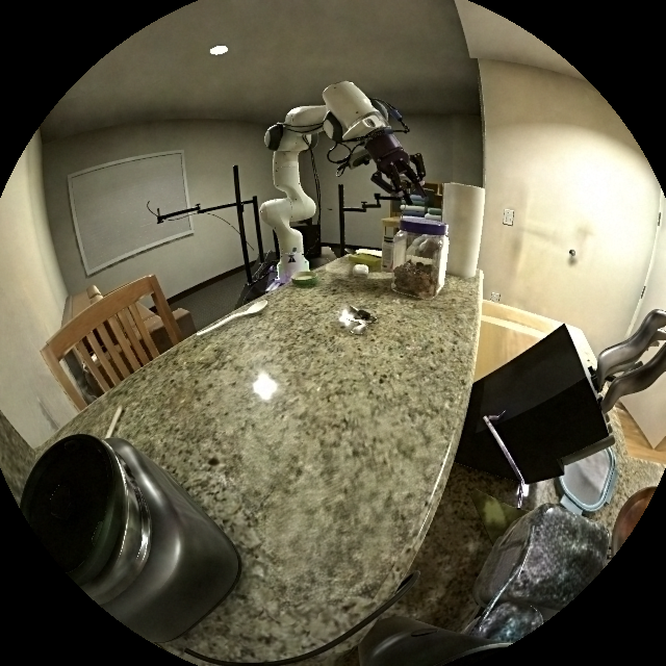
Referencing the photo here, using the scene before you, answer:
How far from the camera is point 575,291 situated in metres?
1.267

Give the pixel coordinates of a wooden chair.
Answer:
[62,346]

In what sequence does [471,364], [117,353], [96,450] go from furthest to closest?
[117,353] > [471,364] > [96,450]

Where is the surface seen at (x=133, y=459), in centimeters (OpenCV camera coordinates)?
(-15.6, 9.9, 13.1)

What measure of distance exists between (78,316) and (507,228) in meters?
2.384

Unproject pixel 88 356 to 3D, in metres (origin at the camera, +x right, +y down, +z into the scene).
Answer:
(-0.703, 0.067, 0.463)

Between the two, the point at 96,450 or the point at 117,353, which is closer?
the point at 96,450

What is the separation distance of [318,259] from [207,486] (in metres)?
1.631

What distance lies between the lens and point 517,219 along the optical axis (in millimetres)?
1345

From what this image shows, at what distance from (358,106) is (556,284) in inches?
77.60

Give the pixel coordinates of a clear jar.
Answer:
(426, 257)

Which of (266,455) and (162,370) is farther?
(162,370)

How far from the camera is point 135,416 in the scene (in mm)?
267

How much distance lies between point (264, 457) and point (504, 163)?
2121 millimetres

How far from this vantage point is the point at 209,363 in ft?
1.224

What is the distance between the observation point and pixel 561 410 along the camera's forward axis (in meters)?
0.184

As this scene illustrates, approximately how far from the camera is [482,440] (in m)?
0.267

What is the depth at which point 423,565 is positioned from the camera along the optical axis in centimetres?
19.1

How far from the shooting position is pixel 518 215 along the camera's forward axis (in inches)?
52.28
